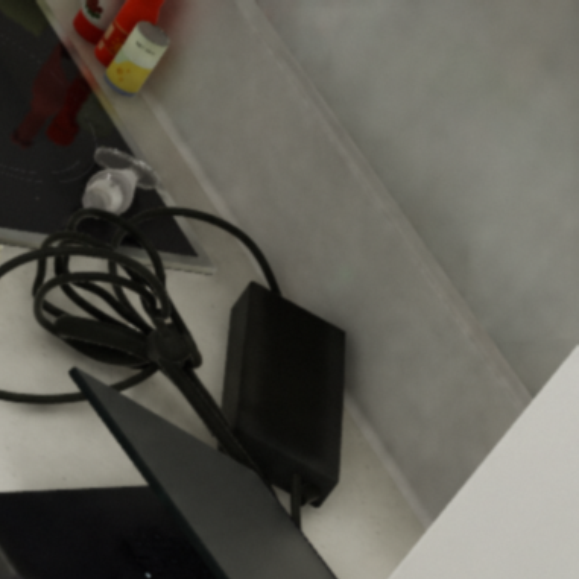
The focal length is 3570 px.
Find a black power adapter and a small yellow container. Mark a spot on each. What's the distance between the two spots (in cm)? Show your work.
Black power adapter: at (280, 427), depth ≈ 212.4 cm
Small yellow container: at (119, 78), depth ≈ 239.7 cm
Difference in the image plane ≈ 24.8 cm
Depth difference = 239.7 - 212.4 = 27.3 cm
Straight-line distance = √(difference in the image plane² + depth difference²) = √(24.8² + 27.3²) = 36.9 cm
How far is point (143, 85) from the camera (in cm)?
242.7
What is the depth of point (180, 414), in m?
2.129
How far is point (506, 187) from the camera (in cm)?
218.9
